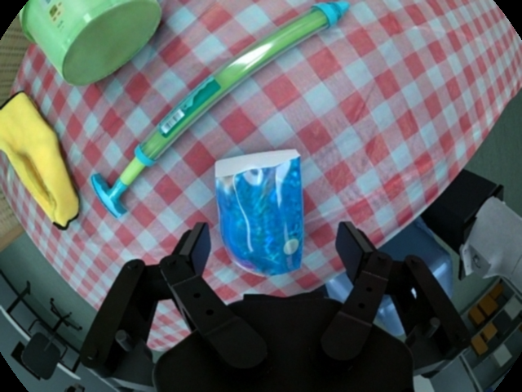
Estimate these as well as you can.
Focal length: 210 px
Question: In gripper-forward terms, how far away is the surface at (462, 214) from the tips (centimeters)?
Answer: 13.5 cm

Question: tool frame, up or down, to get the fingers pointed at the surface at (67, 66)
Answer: up

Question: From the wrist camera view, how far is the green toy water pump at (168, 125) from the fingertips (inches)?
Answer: 6.0 in

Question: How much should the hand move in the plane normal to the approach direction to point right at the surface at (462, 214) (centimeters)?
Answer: right by 41.1 cm / down by 6.9 cm

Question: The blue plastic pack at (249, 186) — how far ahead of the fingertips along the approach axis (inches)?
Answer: 2.1 in

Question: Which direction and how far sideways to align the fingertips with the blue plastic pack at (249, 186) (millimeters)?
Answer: left by 18 mm

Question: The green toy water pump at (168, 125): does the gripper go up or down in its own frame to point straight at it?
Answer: up

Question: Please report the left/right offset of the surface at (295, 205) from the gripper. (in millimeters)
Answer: right by 24 mm

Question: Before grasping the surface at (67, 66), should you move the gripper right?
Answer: no

